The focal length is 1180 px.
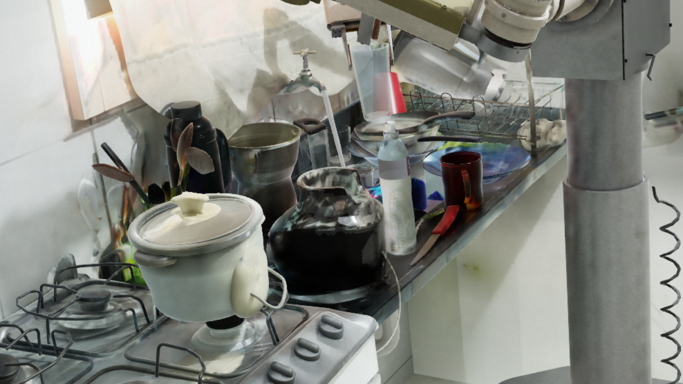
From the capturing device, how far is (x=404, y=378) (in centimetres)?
344.8

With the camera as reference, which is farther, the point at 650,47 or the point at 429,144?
the point at 429,144

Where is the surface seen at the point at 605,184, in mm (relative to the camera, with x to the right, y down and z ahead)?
(476, -14, 2129)

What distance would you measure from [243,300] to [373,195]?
2.973 ft

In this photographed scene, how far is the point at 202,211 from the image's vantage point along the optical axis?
177.8 centimetres

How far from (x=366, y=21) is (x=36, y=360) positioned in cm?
87.5

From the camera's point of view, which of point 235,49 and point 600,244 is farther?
point 235,49

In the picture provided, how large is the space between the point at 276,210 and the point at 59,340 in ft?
2.13

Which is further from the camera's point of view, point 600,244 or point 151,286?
point 600,244

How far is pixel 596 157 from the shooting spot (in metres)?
2.12

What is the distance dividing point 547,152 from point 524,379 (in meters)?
0.53

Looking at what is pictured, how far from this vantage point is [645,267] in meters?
2.20

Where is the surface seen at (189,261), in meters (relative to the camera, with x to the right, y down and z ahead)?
(-0.221, 0.101, 1.711)

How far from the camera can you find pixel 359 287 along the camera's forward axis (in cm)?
215.8

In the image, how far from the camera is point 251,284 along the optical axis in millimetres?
1756

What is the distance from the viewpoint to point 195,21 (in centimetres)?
239.0

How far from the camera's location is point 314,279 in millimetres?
2152
